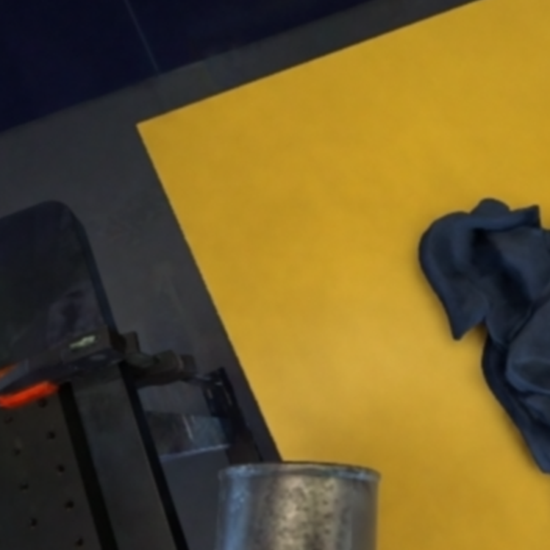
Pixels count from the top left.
What distance separates the surface at [546, 424] from the camera in centimetres?
15.5 centimeters
Please verify whether the lens is less than 42 centimeters from the surface at [505, 227]. Answer yes or no.
yes
What's the distance from my viewpoint to the surface at [446, 266] in centimetres?
23.2 centimeters
Which sits in front relative to the camera, the surface at [539, 372] or the surface at [246, 533]?
the surface at [246, 533]
Check which of the surface at [496, 360] and the surface at [303, 491] is farther from the camera.
the surface at [496, 360]
Say how far the surface at [246, 533] is from the surface at [505, 227]. (in centimetres)
28.8 centimeters
